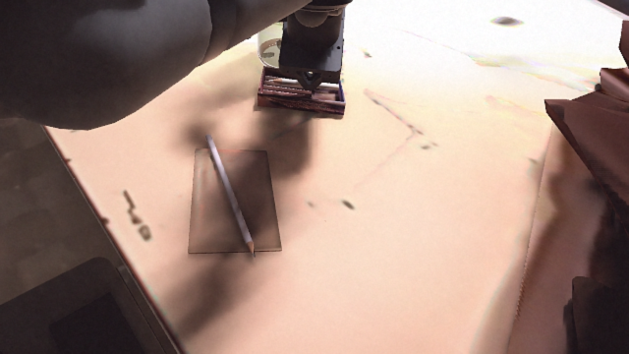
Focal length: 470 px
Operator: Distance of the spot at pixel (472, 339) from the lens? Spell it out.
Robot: Four hundred twenty-five millimetres.
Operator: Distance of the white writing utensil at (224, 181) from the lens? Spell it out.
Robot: Five hundred eight millimetres.
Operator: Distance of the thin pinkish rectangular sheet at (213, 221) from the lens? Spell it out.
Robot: Four hundred eighty-two millimetres.
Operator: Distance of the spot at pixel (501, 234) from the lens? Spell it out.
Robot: Five hundred four millimetres.
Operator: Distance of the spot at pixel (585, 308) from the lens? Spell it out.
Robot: Four hundred sixteen millimetres.
